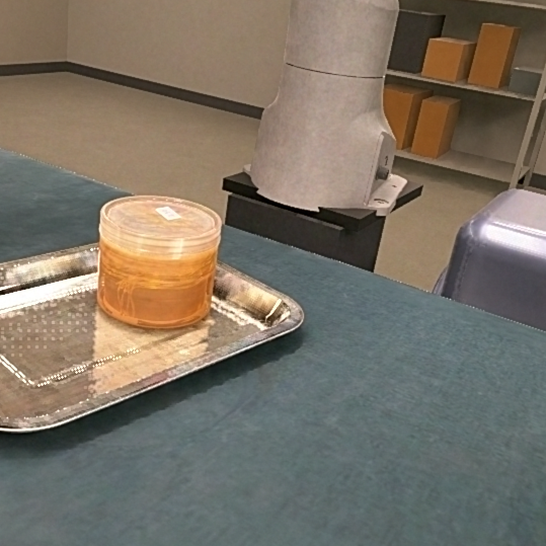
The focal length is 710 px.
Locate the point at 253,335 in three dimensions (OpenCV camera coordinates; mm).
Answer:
(-13, 41, 461)

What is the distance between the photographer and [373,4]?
2.297 ft

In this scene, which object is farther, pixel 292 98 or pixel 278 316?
pixel 292 98

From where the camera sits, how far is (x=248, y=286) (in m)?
0.538

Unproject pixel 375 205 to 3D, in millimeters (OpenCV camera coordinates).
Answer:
(111, -74, 782)

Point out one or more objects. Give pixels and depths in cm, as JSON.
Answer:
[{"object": "jar", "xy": [170, 301], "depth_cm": 47.3}]

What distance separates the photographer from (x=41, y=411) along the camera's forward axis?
0.379 meters

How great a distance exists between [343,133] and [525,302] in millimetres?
252

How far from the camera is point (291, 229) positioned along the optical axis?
0.773m

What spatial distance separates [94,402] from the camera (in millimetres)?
368

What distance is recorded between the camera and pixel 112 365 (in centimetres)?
43.2

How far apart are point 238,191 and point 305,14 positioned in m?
0.201

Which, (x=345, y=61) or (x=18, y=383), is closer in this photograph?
(x=18, y=383)

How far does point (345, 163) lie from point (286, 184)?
0.067 meters

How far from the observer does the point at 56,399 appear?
391mm

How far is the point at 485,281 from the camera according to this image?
74.4cm

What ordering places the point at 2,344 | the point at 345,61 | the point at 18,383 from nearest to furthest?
1. the point at 18,383
2. the point at 2,344
3. the point at 345,61

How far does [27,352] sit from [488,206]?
0.556 metres
